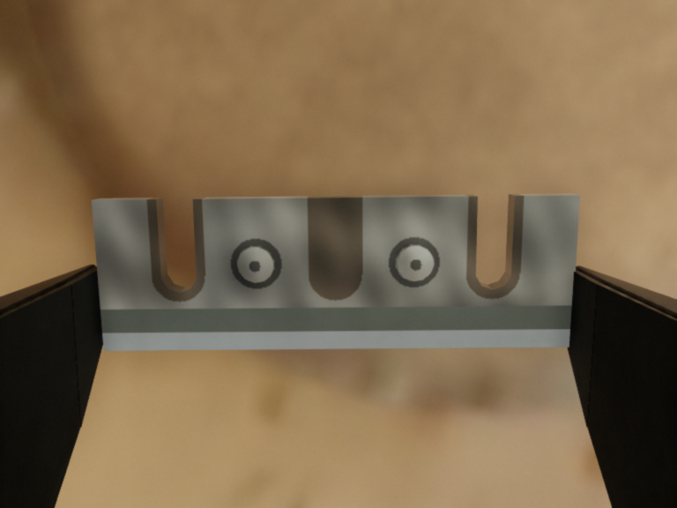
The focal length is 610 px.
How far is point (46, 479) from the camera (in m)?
0.092
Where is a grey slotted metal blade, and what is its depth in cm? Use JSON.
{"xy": [379, 294], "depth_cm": 10.9}
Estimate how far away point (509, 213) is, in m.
0.109
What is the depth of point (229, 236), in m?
0.107
